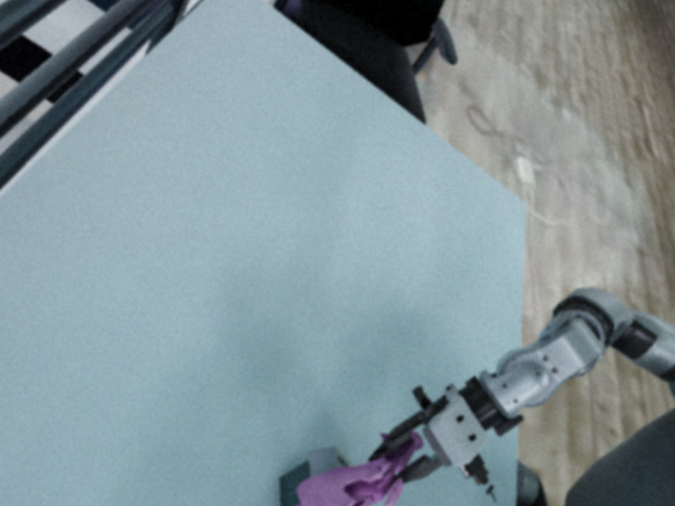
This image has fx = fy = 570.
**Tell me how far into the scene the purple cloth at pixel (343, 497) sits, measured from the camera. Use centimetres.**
About 48.1 cm.

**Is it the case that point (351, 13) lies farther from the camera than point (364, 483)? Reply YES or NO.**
YES.

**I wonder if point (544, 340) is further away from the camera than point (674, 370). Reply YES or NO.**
NO.

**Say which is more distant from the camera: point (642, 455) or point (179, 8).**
Point (179, 8).

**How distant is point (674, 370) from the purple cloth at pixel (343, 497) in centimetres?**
About 44.9 cm.

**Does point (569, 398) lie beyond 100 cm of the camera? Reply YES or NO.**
YES.

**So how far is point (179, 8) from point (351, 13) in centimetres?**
About 62.0 cm.

